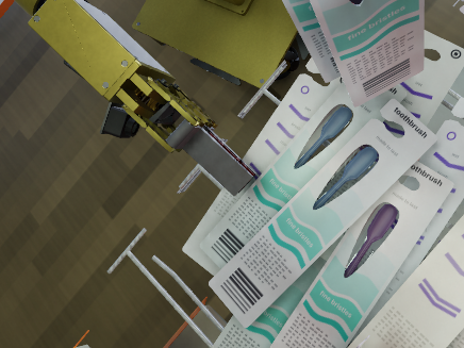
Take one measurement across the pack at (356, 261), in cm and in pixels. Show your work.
Physical span ≈ 5.1 cm
Edges: (335, 248), (388, 282)
Span in pixels = √((388 − 335)² + (282 − 248)²) = 63 px
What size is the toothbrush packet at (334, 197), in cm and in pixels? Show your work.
Physical span ≈ 23.2 cm
Edges: (226, 306), (415, 117)
Span in pixels = √((415 − 226)² + (306 − 117)²) = 267 px
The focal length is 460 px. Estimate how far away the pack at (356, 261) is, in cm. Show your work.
Distance from the camera = focal length × physical span ÷ span in pixels = 460 × 5.1 ÷ 63 = 37.2 cm
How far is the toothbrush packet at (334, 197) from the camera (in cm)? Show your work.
Distance from the camera = focal length × physical span ÷ span in pixels = 460 × 23.2 ÷ 267 = 40.0 cm
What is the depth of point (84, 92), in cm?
177.3
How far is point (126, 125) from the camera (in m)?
0.404
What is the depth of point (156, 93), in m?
0.370
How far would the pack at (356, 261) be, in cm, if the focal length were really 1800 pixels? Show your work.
Distance from the camera = focal length × physical span ÷ span in pixels = 1800 × 5.1 ÷ 63 = 145.7 cm
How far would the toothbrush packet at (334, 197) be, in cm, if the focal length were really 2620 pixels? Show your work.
Distance from the camera = focal length × physical span ÷ span in pixels = 2620 × 23.2 ÷ 267 = 227.7 cm
